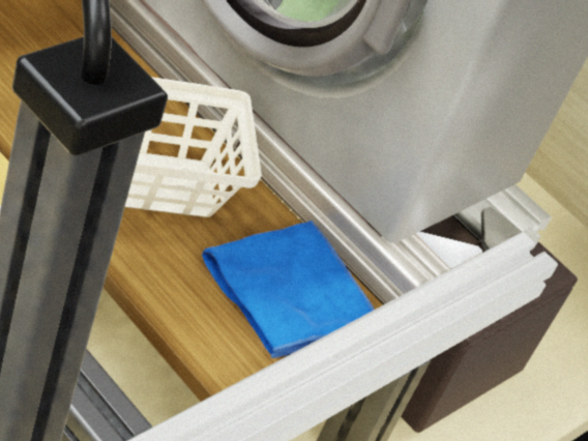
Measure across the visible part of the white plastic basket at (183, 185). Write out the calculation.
Actual size ≈ 10.2 cm
Edges: (189, 215), (209, 86)
Size in the image = √((209 - 189)² + (215 - 86)²) = 131 px
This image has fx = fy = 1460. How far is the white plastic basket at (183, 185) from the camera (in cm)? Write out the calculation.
Distance from the camera = focal length × actual size / size in the image = 1460 × 10.2 / 131 = 113.7 cm
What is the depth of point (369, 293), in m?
1.10
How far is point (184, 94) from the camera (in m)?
1.12
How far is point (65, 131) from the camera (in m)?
0.57
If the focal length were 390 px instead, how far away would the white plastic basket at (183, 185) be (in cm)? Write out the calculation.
Distance from the camera = focal length × actual size / size in the image = 390 × 10.2 / 131 = 30.4 cm
